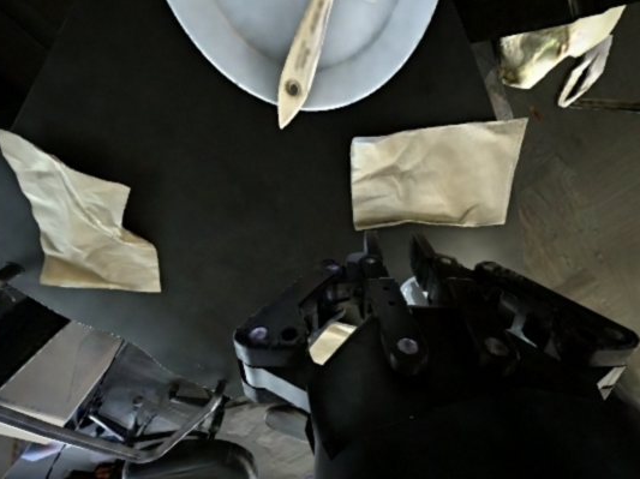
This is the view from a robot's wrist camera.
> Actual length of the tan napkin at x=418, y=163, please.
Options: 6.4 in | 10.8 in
6.4 in
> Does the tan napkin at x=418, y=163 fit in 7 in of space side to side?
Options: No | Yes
Yes
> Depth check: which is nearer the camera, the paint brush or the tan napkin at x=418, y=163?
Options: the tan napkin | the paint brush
the paint brush
